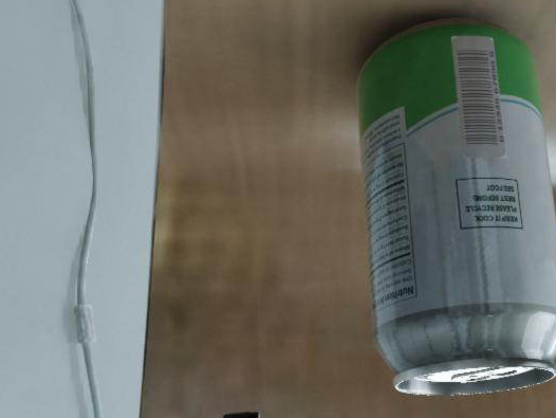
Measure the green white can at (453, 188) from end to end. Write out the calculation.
Physical size ≈ 13.1 cm
Edges: (432, 21), (479, 393)
Size in the image = sqrt((479 - 432)^2 + (393 - 21)^2) = 375 px
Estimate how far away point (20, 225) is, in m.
0.741
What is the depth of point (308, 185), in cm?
41.3
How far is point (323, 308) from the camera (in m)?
0.459
